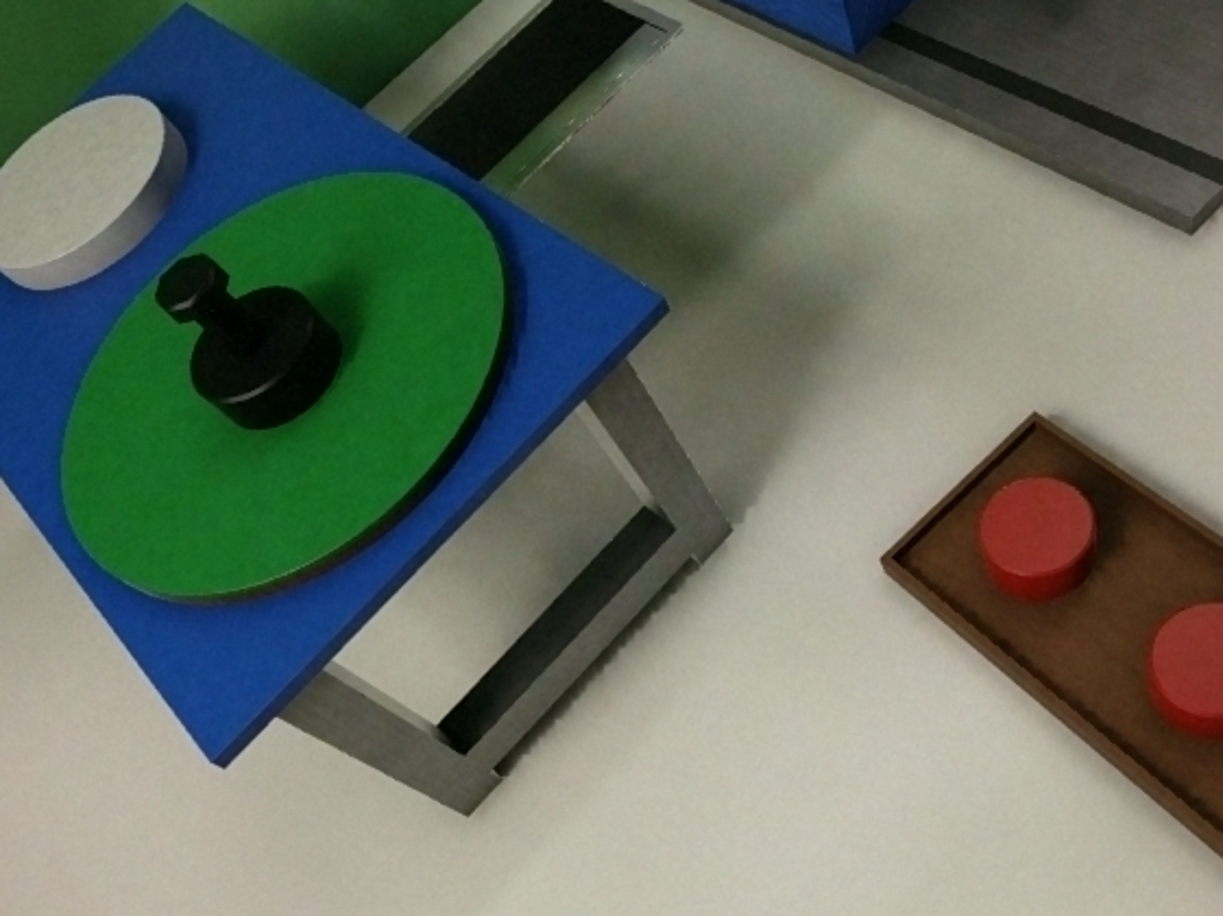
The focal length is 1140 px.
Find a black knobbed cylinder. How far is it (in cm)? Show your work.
Position in the image: (245, 369)
Edge pixels: (192, 385), (289, 288)
Size in pixels = √((289 - 192)² + (385 - 288)²) = 137 px
Real size ≈ 4.0 cm
Depth = focal length × real size / size in pixels = 1140 × 4.0 / 137 = 33.3 cm
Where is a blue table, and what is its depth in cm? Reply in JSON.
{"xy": [38, 232], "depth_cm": 41.2}
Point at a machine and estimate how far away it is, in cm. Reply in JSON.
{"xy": [951, 14], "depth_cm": 49.4}
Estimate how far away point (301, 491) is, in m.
0.321
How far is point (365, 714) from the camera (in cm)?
33.8
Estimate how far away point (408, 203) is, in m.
0.363
